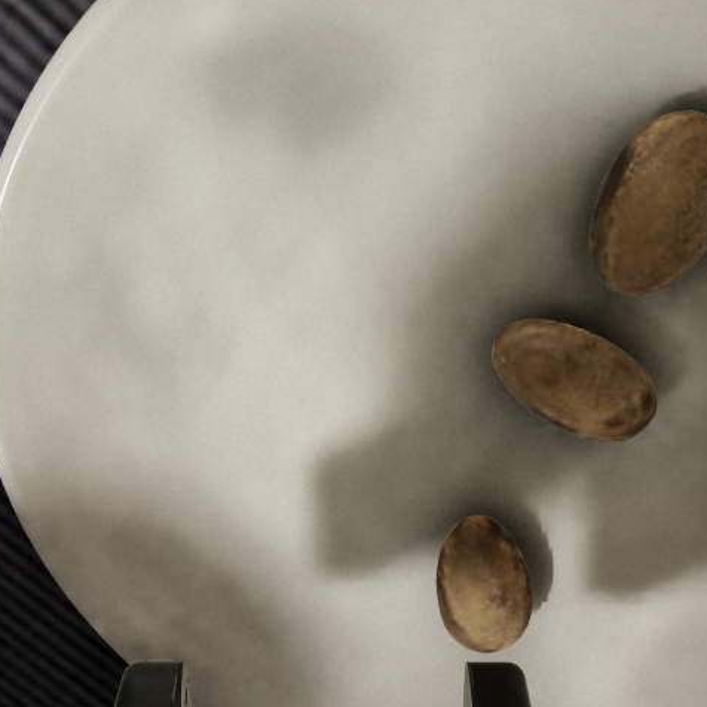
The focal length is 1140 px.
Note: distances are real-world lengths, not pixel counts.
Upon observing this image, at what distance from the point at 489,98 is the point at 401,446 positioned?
0.156 feet

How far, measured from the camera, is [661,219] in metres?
0.12

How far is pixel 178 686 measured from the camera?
0.13 metres

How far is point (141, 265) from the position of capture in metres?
0.14

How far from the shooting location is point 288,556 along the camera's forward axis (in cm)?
15.9

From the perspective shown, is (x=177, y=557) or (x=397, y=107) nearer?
(x=397, y=107)

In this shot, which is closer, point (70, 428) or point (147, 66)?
point (147, 66)

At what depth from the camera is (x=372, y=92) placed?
0.410ft

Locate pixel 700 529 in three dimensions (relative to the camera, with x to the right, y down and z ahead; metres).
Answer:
(0.046, 0.023, 0.150)

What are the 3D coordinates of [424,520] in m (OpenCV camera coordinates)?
(0.010, 0.023, 0.154)

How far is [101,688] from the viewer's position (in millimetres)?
184

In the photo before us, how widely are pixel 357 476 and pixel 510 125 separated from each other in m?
0.05

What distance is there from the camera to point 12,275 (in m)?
0.13

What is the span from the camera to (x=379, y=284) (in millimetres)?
138

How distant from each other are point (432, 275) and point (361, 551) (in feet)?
0.14

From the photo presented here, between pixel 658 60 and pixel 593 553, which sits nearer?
pixel 658 60

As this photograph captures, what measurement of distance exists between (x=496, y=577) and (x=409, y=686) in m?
0.03

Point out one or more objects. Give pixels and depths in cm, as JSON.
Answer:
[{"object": "beans", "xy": [670, 216], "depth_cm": 11.9}]
